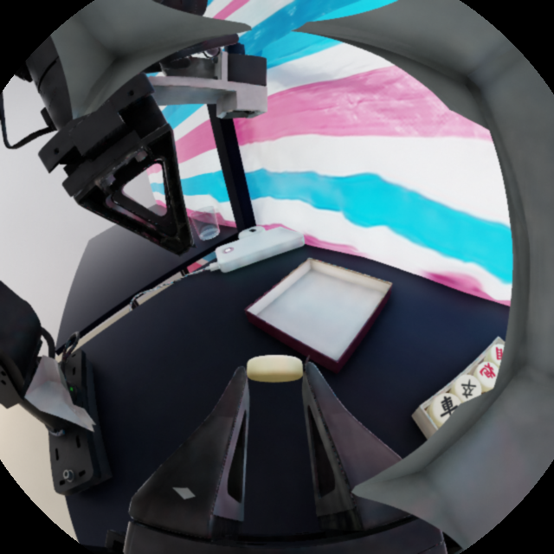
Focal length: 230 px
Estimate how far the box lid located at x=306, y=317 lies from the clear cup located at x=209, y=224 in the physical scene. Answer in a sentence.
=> A straight line from the clear cup located at x=209, y=224 to the box lid located at x=306, y=317 would be 14.1 in long.
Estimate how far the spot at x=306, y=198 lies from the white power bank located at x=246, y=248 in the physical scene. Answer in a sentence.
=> A straight line from the white power bank located at x=246, y=248 to the spot at x=306, y=198 would be 5.1 in long.
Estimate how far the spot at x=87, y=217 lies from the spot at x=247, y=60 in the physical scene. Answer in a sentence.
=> A straight line from the spot at x=247, y=60 to the spot at x=87, y=217 would be 71.8 in long.
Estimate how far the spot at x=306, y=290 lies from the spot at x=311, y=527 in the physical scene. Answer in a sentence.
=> A straight line from the spot at x=311, y=527 to the spot at x=306, y=290 would be 10.0 in long.
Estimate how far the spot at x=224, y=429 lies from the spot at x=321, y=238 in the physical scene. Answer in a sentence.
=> A straight line from the spot at x=321, y=238 to the spot at x=224, y=429 would be 13.2 in long.
